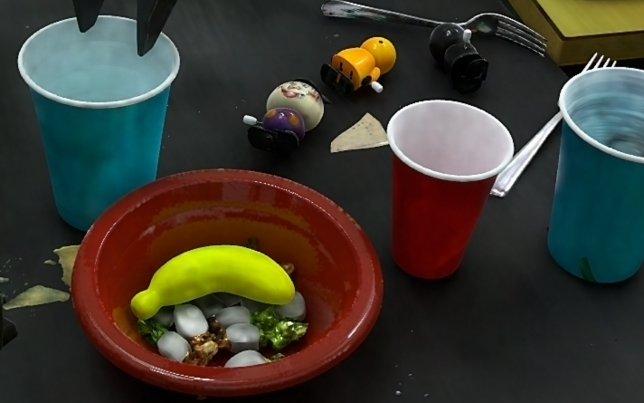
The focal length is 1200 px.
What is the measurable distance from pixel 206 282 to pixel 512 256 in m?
0.21

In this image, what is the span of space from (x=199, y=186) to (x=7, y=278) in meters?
0.13

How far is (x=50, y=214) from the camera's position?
0.79m

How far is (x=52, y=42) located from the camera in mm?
750

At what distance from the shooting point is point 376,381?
2.314ft

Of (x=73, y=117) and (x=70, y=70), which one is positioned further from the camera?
(x=70, y=70)

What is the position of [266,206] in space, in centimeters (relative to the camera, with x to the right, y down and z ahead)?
(-3.5, 0.3, 75.4)

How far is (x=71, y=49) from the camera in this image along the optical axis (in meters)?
0.76

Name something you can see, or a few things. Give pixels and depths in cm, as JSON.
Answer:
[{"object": "yellow banana", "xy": [255, 282], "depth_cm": 71.1}, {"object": "teal cup", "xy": [590, 185], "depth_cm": 73.1}, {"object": "red cup", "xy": [465, 154], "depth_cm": 76.8}, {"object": "dark toy", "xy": [448, 37], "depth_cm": 94.2}]

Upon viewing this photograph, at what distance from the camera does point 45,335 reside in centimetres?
71.0

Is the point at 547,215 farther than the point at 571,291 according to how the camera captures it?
Yes

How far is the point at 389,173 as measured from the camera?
0.85m

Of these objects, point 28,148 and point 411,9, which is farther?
point 411,9

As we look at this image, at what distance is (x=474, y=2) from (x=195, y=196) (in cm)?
39.9

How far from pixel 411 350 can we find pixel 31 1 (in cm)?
46.4

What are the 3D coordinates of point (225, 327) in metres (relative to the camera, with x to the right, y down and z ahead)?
(-0.057, 0.075, 0.713)

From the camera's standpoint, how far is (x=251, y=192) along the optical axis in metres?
0.75

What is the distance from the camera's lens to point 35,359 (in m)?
0.69
